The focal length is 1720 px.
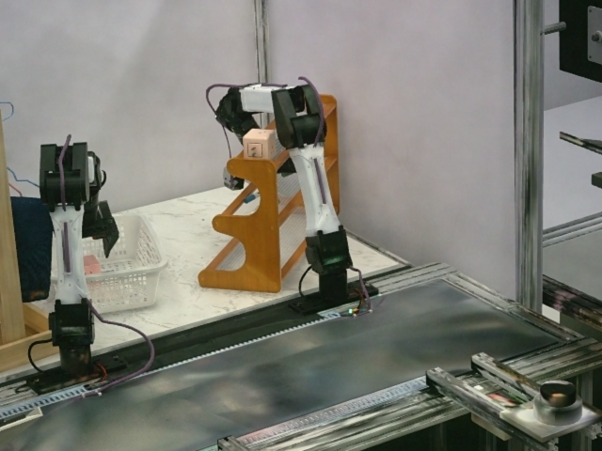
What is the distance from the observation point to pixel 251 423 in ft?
10.54

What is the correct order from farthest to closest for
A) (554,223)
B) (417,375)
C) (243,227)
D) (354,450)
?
(554,223), (243,227), (417,375), (354,450)

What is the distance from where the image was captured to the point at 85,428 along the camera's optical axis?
3224 mm

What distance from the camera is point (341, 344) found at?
351.7 cm

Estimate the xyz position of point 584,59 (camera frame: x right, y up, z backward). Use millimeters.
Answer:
(580, 340, -3519)

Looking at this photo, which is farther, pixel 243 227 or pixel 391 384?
pixel 243 227

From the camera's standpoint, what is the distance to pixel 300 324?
3623 millimetres

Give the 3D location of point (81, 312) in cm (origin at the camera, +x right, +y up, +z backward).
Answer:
(-43.3, -17.1, -338.9)

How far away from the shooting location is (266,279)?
3776mm

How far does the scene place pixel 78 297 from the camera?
339.0 cm

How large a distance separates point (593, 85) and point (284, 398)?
6.846 feet

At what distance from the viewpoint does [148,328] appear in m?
3.64

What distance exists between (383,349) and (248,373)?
0.933ft

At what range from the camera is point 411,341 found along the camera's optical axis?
138.38 inches

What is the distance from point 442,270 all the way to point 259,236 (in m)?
0.43

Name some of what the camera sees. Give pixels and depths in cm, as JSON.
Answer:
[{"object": "white plastic basket", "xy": [131, 235], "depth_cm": 398.8}]

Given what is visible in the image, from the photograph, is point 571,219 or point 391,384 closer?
point 391,384

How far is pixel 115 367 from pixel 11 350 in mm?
215
